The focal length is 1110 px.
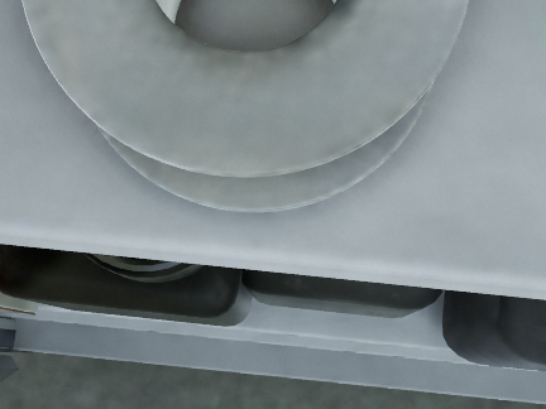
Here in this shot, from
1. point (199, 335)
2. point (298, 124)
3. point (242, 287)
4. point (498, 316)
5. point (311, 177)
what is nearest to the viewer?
point (298, 124)

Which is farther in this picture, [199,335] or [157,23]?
[199,335]

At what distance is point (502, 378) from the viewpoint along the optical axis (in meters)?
1.016

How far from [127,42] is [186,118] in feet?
0.036

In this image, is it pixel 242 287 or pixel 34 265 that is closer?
pixel 34 265

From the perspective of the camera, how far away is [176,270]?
41.2 centimetres

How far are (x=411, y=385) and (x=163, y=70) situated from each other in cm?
92.2

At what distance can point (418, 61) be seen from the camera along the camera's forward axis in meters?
0.123

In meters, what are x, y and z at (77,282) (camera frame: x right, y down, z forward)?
(-0.076, 0.030, 0.440)

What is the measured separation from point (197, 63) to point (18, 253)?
333mm

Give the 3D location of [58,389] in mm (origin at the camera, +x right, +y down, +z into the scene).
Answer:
(-227, 196, 1193)

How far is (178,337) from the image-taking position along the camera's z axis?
1.028 m

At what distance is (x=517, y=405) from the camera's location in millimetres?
1178

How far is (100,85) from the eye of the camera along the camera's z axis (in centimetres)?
12.4

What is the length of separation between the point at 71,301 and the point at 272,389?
0.762m

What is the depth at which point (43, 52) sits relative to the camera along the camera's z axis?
12.4 centimetres

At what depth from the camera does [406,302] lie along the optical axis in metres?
0.457
